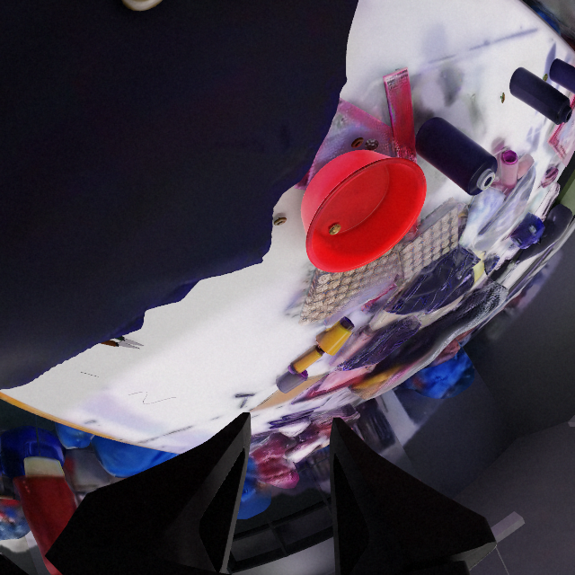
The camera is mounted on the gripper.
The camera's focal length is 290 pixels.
Which is further off, the dark purple thread spool seen at column 467, row 154 or the dark purple packet seen at column 434, row 274? the dark purple packet
distance from the surface at column 122, row 281 to the dark purple packet seen at column 434, row 274 in centimetres? 54.0 centimeters
Identify whichever of the red bowl seen at column 368, row 206 and the red strip seen at column 401, row 89 lies farther from the camera. the red bowl
Distance from the red bowl seen at column 368, row 206 to the red strip seen at column 401, row 89 in centimetres? 15.5 centimeters
how far is it the dark purple thread spool seen at column 467, row 154 to the surface at column 132, row 65
In centimetres, please. 29.6 centimeters
